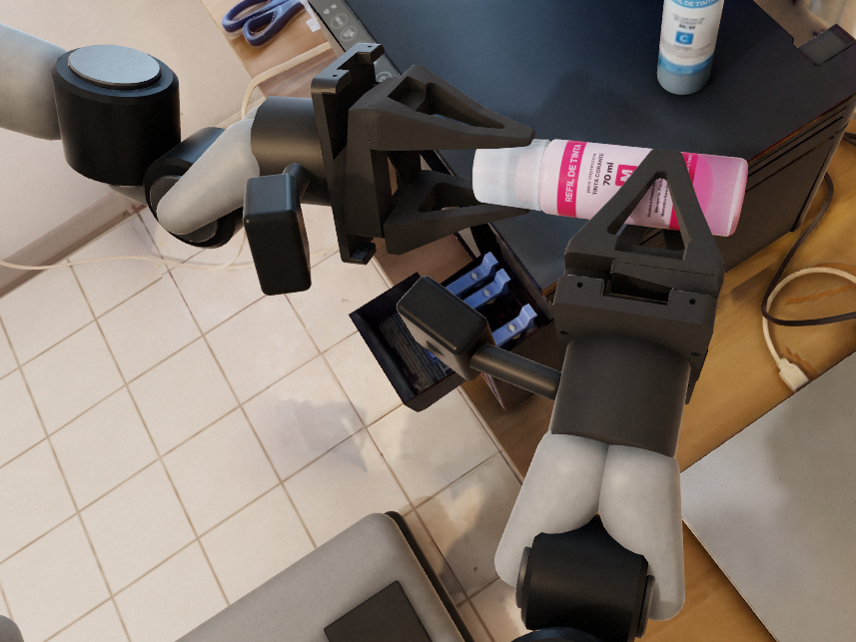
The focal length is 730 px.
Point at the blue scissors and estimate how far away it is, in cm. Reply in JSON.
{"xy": [274, 8], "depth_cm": 85.1}
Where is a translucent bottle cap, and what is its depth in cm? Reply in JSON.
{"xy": [506, 166], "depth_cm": 36.5}
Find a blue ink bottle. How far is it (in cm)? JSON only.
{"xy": [701, 28], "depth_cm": 46.9}
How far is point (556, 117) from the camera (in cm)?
53.7
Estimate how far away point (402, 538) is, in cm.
130.4
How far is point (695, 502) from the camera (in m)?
0.584
